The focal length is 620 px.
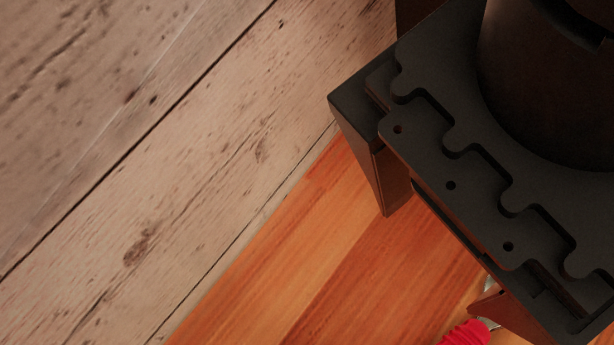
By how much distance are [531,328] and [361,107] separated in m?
0.077

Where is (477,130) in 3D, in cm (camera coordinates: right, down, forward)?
(4.2, -1.0, 15.2)

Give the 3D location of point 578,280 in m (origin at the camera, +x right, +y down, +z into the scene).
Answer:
(0.063, 0.025, 0.143)

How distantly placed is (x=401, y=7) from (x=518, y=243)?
0.745ft

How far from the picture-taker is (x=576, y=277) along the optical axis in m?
0.139

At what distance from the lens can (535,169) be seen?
0.147 meters

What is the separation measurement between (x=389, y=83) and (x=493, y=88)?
0.101 feet

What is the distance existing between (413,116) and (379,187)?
5.8 centimetres

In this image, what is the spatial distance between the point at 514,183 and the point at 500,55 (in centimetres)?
3.3

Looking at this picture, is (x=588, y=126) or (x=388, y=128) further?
(x=388, y=128)

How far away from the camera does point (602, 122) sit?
12.1 cm

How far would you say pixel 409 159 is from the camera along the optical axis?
0.158 metres

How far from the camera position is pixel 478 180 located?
0.154m

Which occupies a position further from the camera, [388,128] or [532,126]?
[388,128]

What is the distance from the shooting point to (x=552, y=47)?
0.110 metres

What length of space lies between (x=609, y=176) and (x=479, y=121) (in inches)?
1.27

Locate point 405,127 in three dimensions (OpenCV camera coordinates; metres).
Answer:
(0.026, -0.012, 0.161)

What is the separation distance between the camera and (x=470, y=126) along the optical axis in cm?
15.3

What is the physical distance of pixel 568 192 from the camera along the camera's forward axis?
0.145 m

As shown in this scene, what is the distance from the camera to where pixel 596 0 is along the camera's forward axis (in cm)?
9.2
